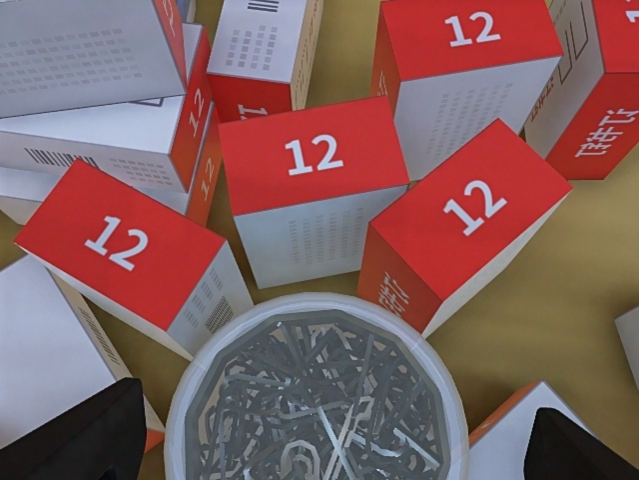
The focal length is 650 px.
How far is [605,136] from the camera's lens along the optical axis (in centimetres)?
16.0

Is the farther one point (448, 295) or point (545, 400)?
point (545, 400)

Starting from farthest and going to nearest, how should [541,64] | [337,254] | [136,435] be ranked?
[337,254], [541,64], [136,435]

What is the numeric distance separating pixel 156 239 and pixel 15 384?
0.05 metres

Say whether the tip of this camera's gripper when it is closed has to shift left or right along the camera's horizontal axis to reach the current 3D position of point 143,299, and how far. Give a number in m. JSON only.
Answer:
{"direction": "left", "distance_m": 0.035}

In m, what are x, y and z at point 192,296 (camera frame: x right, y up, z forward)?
(-0.024, -0.010, 0.121)

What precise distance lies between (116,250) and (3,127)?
47mm

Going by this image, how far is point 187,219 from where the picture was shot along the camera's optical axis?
124 mm

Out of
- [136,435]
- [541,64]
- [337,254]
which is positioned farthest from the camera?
[337,254]

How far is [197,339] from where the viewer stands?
138 mm

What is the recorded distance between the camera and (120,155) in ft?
0.48

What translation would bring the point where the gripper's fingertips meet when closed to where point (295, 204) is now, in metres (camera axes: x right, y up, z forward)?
(-0.007, 0.038, 0.014)

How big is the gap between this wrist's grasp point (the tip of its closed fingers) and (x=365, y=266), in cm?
4.3

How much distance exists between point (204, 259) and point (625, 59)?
0.314 feet

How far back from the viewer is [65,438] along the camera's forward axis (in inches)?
3.25

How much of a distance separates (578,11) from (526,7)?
0.02 metres

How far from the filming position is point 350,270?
0.17 m

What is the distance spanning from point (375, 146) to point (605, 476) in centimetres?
7.2

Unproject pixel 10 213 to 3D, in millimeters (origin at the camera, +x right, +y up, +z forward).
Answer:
(-82, 7, 173)

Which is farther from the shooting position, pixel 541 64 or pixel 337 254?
pixel 337 254

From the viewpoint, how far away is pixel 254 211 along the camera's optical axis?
12.5cm

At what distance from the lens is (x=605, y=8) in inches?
5.51

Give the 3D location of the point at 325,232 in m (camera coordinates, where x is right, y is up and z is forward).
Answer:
(0.001, 0.002, 0.143)

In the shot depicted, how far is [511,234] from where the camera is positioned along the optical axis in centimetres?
12.3

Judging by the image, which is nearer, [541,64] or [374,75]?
[541,64]

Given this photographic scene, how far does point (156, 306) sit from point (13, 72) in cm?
5.7

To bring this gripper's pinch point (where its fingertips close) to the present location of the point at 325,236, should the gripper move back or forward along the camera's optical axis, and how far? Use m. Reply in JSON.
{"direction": "forward", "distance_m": 0.034}
